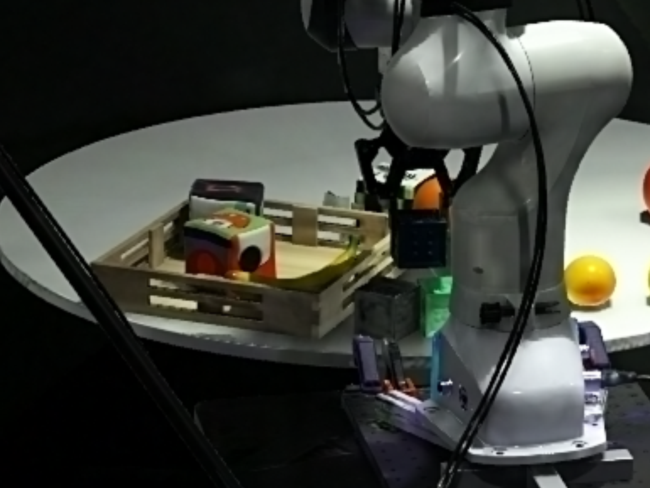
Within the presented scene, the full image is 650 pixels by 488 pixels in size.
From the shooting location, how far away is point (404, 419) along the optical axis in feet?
12.925

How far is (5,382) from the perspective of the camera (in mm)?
5635

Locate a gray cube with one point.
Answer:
(400, 319)

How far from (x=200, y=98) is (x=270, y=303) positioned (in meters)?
1.107

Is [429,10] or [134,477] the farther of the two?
[134,477]

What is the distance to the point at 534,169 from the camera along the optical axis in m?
3.804

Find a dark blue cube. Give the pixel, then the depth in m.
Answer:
[421,250], 4.347 m

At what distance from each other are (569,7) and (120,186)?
2.543 feet

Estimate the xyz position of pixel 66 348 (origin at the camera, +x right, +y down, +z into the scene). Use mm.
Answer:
(-366, 148, 5609)

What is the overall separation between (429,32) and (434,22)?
0.037 feet

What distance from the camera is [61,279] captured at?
4591 millimetres

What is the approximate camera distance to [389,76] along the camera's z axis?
3757 millimetres

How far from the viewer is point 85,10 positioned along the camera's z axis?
5.444 metres

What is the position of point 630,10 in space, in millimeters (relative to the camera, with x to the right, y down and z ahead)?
(415, -317, 5364)

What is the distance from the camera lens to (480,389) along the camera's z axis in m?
3.789

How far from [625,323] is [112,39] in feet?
4.100

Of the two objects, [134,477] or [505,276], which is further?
[134,477]

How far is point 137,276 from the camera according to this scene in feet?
14.622

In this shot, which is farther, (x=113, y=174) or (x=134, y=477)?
(x=134, y=477)
